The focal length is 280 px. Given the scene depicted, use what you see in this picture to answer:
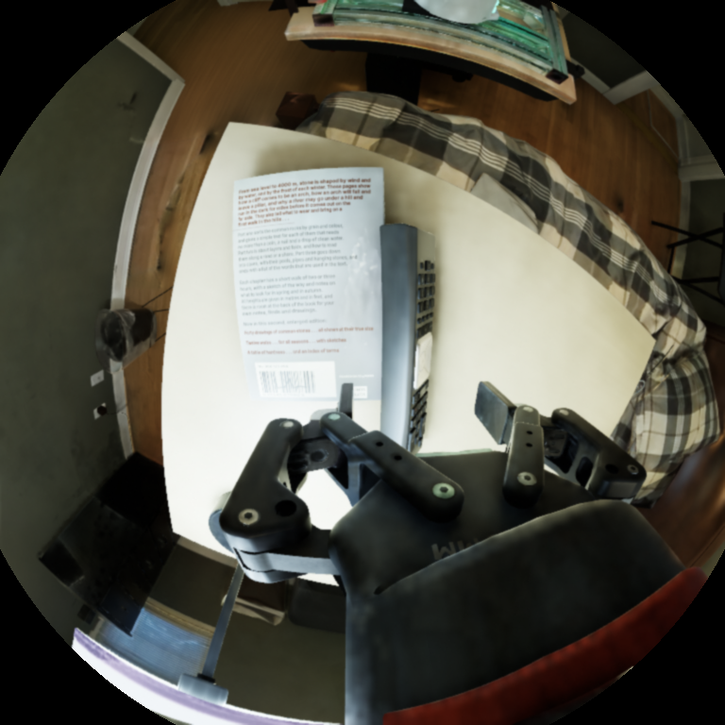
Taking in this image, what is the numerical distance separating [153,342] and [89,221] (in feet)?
2.593

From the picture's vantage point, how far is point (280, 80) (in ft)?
2.873

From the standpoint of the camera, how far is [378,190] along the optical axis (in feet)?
0.537

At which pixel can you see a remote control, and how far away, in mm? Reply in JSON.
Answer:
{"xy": [413, 360], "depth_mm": 186}

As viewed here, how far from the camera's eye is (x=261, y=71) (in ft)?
2.761

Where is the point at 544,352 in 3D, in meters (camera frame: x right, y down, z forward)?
(0.177, -0.010, 0.234)

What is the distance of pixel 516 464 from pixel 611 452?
0.048 metres

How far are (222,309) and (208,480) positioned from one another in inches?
8.17

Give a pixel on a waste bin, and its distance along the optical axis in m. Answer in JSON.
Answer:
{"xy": [138, 328], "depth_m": 1.116}

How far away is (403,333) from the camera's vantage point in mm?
180

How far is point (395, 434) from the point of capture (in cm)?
20.6

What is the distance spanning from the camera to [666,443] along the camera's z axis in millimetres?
623

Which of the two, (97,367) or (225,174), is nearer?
(225,174)

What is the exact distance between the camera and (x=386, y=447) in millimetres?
84

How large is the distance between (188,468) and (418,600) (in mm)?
343

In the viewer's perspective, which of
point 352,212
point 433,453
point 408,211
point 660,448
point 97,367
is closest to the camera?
point 433,453

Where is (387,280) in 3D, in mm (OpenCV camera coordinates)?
(16, -52, 175)

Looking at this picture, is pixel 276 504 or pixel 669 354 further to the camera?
pixel 669 354

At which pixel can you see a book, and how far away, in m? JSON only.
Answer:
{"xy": [290, 288], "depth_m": 0.185}

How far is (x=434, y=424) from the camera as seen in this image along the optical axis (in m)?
0.256
